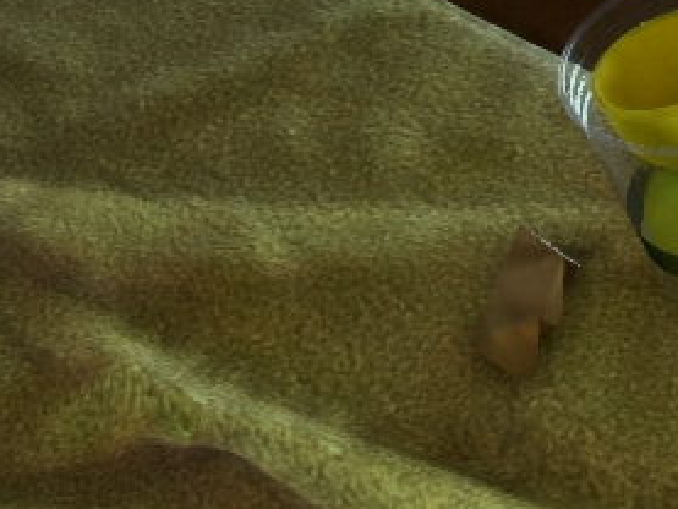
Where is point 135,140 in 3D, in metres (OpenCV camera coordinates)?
(-0.083, -0.047, 1.150)

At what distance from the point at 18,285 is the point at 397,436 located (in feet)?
0.610

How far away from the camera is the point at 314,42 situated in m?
1.163

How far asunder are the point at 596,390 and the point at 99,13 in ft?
1.165

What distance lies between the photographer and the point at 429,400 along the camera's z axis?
3.288 ft

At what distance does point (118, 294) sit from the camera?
1.078 m

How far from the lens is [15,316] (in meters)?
1.082

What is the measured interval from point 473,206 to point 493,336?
3.75 inches

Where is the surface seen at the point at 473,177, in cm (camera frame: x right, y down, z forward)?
(5.2, -3.0, 108.4)

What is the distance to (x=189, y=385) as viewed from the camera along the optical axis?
3.321 ft

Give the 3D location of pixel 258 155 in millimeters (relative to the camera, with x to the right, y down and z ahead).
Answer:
(-33, -40, 1126)

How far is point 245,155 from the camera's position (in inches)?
44.41

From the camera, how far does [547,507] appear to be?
0.935 meters

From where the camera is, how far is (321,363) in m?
1.026

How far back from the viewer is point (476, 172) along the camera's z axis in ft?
3.561
